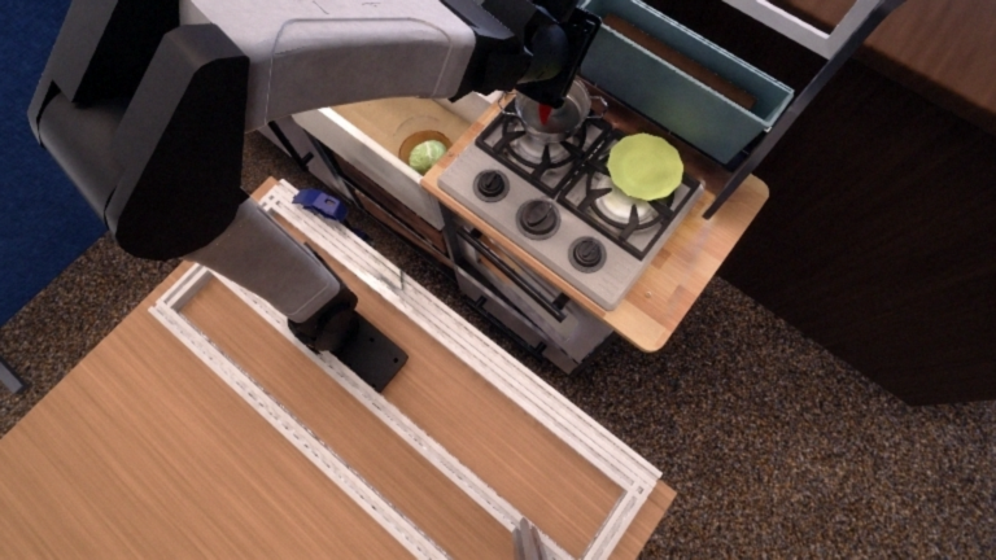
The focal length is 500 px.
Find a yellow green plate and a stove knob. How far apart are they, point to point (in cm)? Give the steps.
Yellow green plate: pixel (658, 165), depth ≈ 65.5 cm
Stove knob: pixel (542, 211), depth ≈ 63.9 cm
Difference across the image ≈ 16.4 cm
Depth difference = 65.5 - 63.9 = 1.6 cm
Straight-line distance = √(difference across the image² + depth difference²) = √(16.4² + 1.6²) = 16.5 cm
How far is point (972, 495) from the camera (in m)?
1.048
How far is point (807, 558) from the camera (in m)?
1.017
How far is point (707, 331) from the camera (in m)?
1.160
